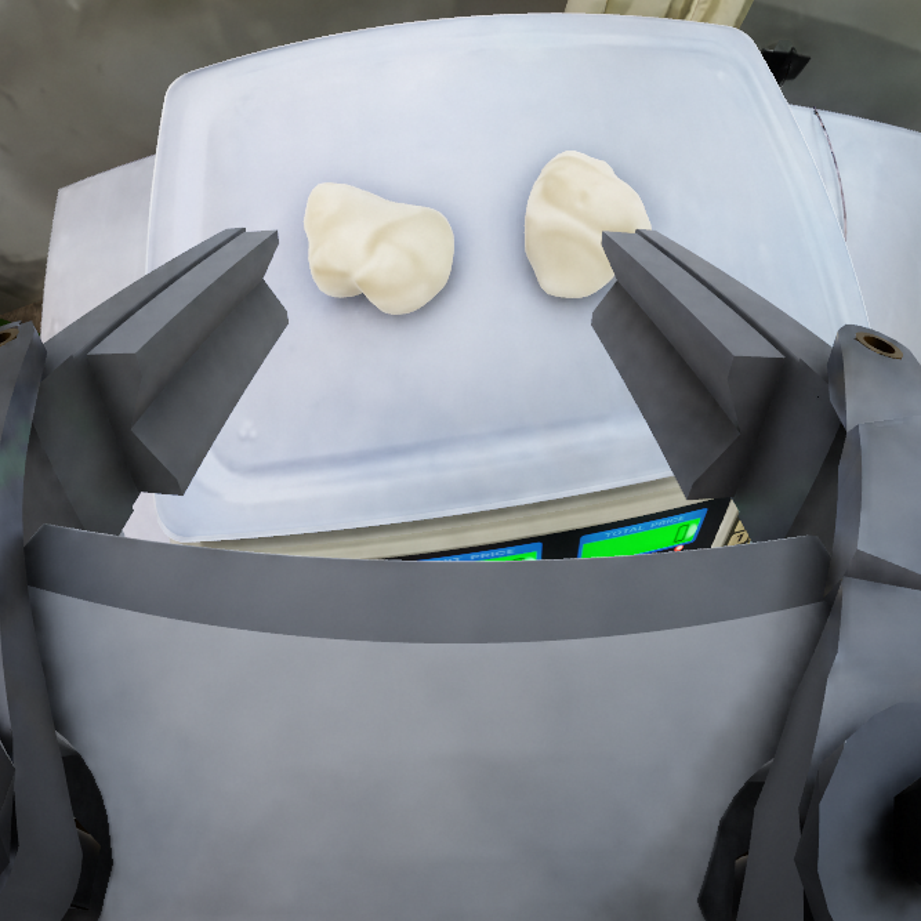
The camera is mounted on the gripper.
The lateral correction needed for the surface at x=278, y=352 is to the left.
In end-effector coordinates, the vertical delta from the gripper's pointing axis to the surface at x=278, y=352 is 5 cm down.
Straight-line range from the fingertips to the surface at x=684, y=116: 18 cm.
The surface at x=403, y=218 lies roughly 7 cm from the fingertips.
